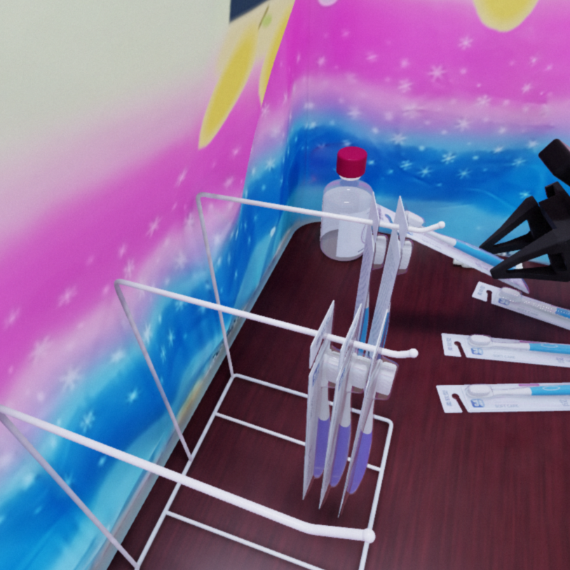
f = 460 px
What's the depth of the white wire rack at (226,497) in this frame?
approx. 207 millimetres
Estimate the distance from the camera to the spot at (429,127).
approx. 670 millimetres
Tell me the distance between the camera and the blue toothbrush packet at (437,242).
approx. 538 millimetres
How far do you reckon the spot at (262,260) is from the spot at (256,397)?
approx. 235 millimetres
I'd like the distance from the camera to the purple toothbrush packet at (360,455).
approx. 359 millimetres
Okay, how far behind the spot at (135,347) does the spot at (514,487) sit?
approx. 135 millimetres
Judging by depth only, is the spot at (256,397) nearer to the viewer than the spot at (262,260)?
yes
